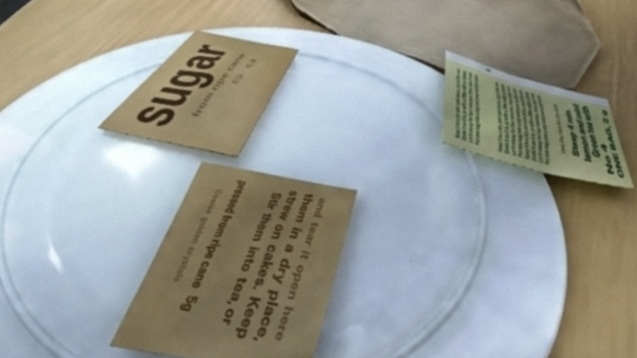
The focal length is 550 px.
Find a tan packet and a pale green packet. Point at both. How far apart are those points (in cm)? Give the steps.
Tan packet: pixel (212, 304), depth: about 12.7 cm
Pale green packet: pixel (475, 115), depth: about 18.2 cm
Gap across the image: about 9.5 cm
Depth gap = 18.2 - 12.7 = 5.5 cm
Distance = sqrt(gap across the image^2 + depth gap^2) = sqrt(9.5^2 + 5.5^2) = 11.0 cm
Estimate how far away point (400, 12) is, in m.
0.238
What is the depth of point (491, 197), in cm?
16.4
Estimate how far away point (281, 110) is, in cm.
18.0
